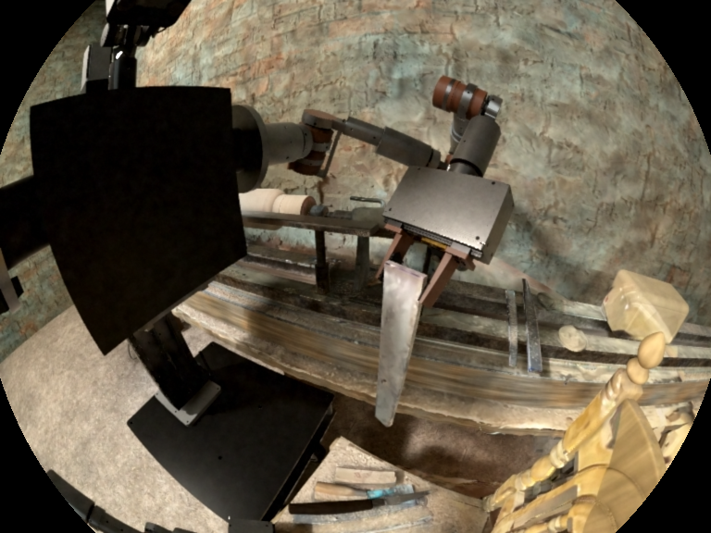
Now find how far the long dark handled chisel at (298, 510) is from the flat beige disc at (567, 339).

67.4 cm

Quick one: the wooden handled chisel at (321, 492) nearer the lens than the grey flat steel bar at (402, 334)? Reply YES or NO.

NO

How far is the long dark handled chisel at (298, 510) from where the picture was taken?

33.6 cm

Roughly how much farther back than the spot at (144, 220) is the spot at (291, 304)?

45.1 cm

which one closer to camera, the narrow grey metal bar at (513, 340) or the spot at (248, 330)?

the narrow grey metal bar at (513, 340)

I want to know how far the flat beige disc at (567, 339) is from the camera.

41.8 cm

